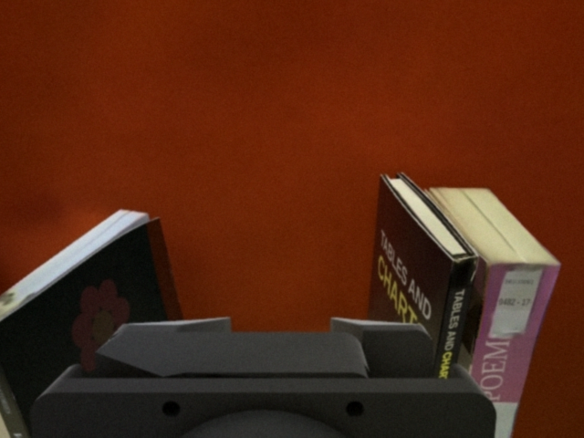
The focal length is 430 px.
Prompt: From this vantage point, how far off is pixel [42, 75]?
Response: ~34.9 centimetres

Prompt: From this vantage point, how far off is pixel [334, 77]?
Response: ~37.8 centimetres

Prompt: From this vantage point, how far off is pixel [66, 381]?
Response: ~9.8 centimetres

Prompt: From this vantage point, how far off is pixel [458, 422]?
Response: ~9.5 centimetres

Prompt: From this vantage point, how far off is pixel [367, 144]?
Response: ~41.0 centimetres

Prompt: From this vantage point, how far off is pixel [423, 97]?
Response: ~39.6 centimetres

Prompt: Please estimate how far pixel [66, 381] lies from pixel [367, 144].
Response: ~35.1 centimetres

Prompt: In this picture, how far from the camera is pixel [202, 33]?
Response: ~34.9 centimetres

